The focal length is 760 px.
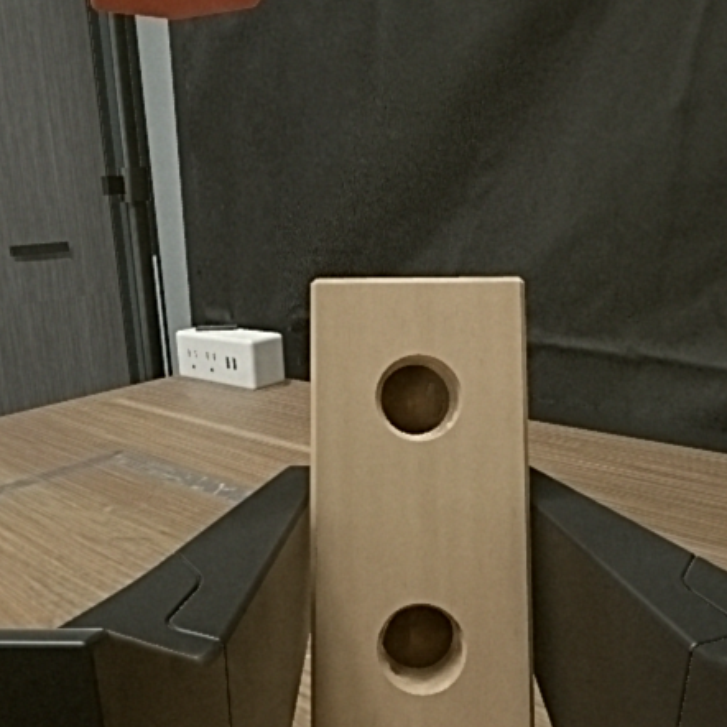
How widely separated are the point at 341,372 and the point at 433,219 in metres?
0.659

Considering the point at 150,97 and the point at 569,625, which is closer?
the point at 569,625

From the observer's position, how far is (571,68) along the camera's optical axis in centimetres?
62.1

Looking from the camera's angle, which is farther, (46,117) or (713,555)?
(46,117)

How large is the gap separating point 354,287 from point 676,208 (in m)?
0.553

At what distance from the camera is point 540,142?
64.9cm

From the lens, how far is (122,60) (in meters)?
0.996

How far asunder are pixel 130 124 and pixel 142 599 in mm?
1050

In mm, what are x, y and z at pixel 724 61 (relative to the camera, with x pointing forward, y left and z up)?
(544, -250, 210)

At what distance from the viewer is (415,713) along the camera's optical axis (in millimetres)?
89

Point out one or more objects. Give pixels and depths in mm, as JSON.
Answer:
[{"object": "wooden block", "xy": [407, 451], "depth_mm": 92}, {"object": "white box", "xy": [239, 362], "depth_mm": 793}]

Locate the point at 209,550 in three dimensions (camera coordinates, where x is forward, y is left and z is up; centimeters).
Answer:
(7.7, 1.6, -1.9)

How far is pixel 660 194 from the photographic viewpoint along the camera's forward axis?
0.590 meters

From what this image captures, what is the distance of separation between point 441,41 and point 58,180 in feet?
4.399

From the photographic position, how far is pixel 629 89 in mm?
593

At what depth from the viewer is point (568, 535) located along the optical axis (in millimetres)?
83

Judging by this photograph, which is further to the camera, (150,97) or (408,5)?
(150,97)

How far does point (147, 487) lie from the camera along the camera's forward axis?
1.726 feet
